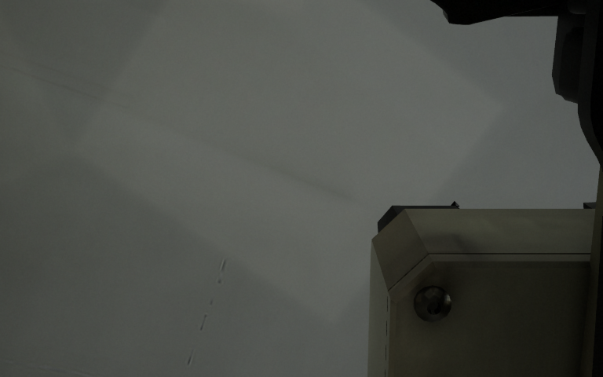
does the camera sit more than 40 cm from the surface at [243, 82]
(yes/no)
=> No
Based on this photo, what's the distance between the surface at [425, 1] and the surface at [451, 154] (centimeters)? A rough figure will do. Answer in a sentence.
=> The distance separating the surface at [425, 1] and the surface at [451, 154] is roughly 5 cm.
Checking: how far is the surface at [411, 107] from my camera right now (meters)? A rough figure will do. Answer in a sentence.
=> Seen from the camera, the surface at [411, 107] lies at a depth of 0.23 m.
